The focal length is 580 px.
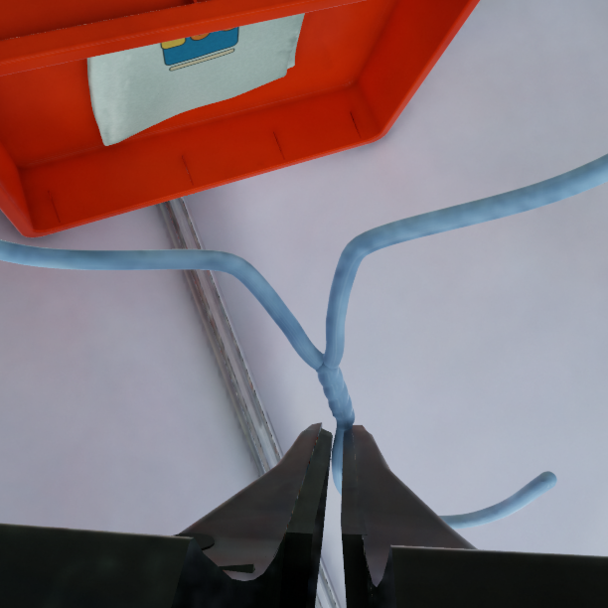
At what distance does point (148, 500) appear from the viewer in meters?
0.61

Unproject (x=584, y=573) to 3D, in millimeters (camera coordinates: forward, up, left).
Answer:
(30, -14, -14)

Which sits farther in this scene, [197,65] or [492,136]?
[492,136]

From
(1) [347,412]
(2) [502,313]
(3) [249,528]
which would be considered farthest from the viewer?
(2) [502,313]

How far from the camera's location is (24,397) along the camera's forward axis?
1.762ft

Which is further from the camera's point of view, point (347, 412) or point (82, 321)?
point (82, 321)

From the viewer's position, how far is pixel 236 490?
742 mm

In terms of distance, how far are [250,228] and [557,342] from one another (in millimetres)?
423

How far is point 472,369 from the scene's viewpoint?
0.70 m

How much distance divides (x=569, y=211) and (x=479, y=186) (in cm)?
10.4

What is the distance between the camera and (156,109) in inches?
23.12

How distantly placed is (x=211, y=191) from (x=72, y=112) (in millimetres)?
286

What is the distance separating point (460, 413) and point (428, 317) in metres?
0.12

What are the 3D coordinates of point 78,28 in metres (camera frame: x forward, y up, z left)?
(0.368, 0.175, 0.143)

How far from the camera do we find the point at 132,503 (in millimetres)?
595

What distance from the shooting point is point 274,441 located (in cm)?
78.7

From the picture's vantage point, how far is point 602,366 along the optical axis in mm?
636
